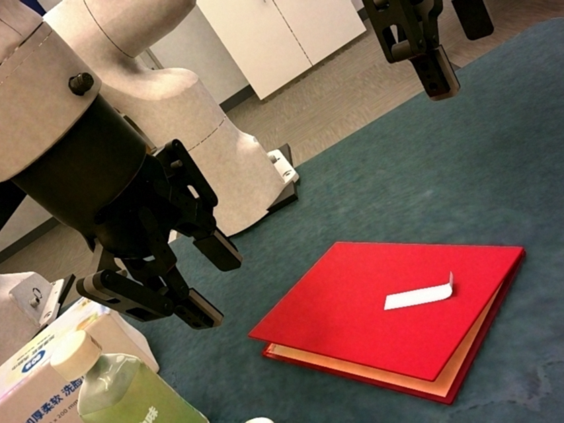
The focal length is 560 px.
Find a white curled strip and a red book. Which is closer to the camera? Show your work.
White curled strip: at (424, 297), depth ≈ 47.7 cm
Red book: at (356, 291), depth ≈ 53.8 cm
Compare the depths: 47.7 < 53.8
Answer: white curled strip
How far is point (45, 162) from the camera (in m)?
0.312
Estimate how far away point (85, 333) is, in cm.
46.5
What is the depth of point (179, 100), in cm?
75.6
